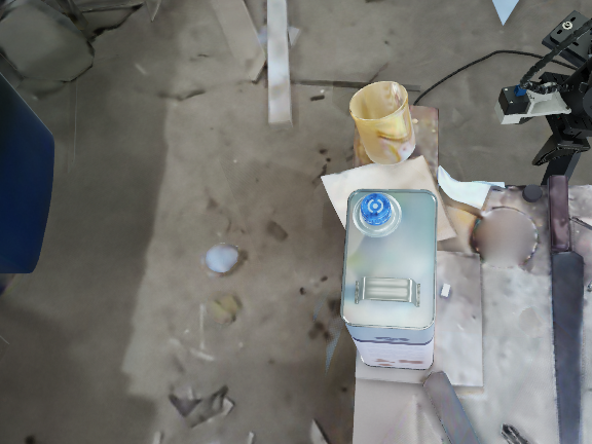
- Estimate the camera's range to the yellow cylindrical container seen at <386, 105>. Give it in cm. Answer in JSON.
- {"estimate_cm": 117.3}
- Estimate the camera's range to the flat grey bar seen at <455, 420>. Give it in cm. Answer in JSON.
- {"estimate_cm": 103.0}
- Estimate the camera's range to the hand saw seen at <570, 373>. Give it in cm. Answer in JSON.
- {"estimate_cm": 103.8}
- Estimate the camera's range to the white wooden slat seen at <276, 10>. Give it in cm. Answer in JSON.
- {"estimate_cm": 270.4}
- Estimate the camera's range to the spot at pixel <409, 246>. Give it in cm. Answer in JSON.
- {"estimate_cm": 84.4}
